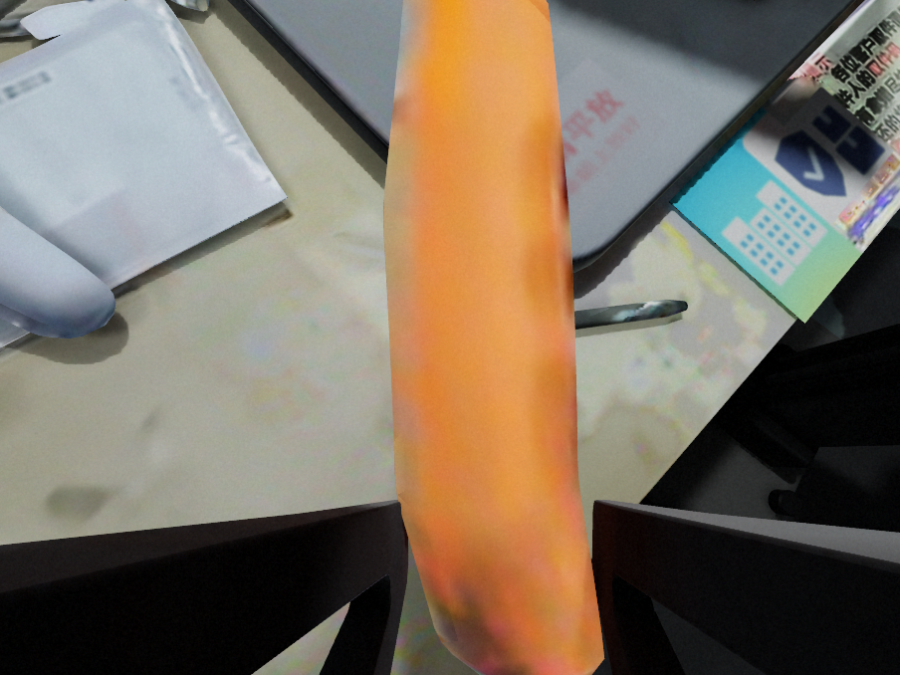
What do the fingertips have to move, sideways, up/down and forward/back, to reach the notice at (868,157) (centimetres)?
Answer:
right by 23.2, up by 12.7, forward by 22.2
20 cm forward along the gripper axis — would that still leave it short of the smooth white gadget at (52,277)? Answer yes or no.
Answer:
no
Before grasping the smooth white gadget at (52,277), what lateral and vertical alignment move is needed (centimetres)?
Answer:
left by 17.4, up by 5.0
